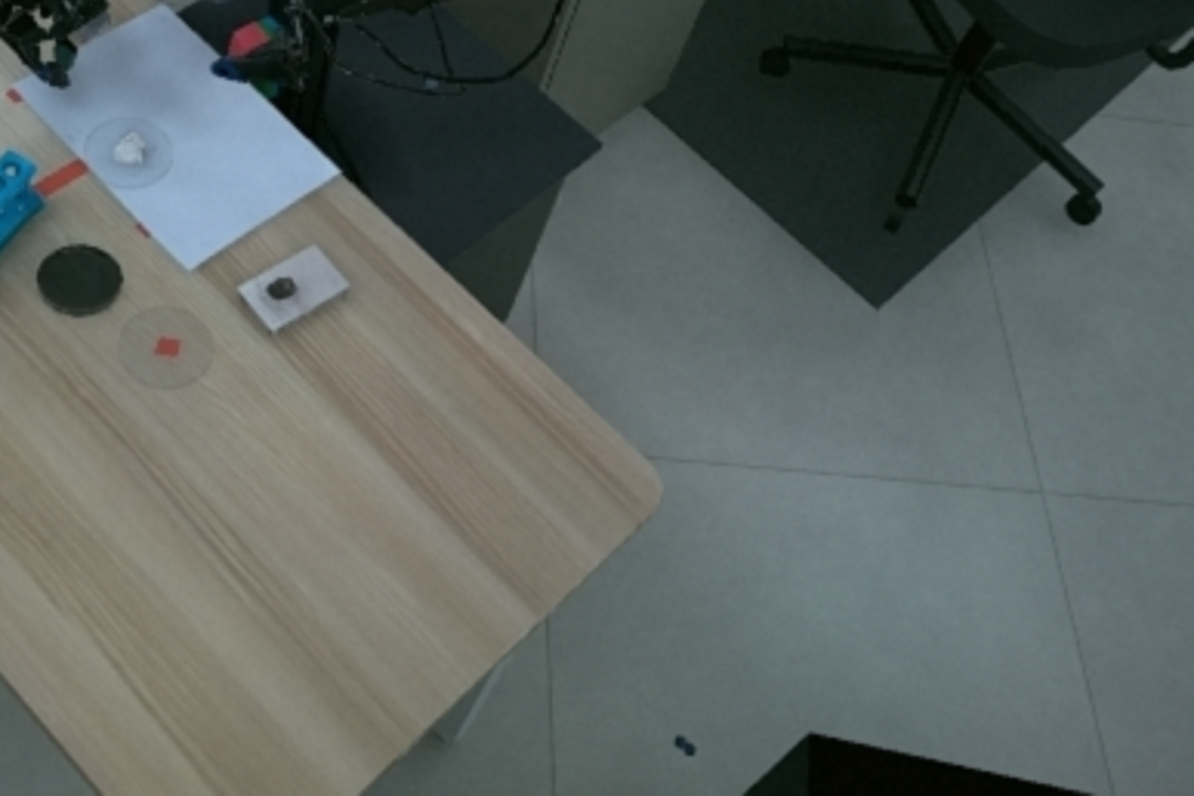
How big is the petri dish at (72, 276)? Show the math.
Real size ≈ 9.0 cm
Edges: (33, 277), (125, 277)
Size in pixels = 125 - 33 = 92 px
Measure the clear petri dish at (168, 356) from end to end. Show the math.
Real size ≈ 9.5 cm
Edges: (118, 348), (215, 348)
Size in pixels = 215 - 118 = 97 px
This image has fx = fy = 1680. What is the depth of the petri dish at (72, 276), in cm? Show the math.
Depth = focal length · real size / size in pixels = 1680 · 9.0 / 92 = 164.3 cm
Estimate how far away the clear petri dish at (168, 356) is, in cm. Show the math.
Depth = focal length · real size / size in pixels = 1680 · 9.5 / 97 = 164.5 cm
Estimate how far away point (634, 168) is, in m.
2.86
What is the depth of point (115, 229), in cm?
171.8
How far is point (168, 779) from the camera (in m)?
1.41
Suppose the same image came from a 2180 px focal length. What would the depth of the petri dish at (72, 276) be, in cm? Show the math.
Depth = focal length · real size / size in pixels = 2180 · 9.0 / 92 = 213.3 cm
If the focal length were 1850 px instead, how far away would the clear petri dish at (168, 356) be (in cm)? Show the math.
Depth = focal length · real size / size in pixels = 1850 · 9.5 / 97 = 181.2 cm
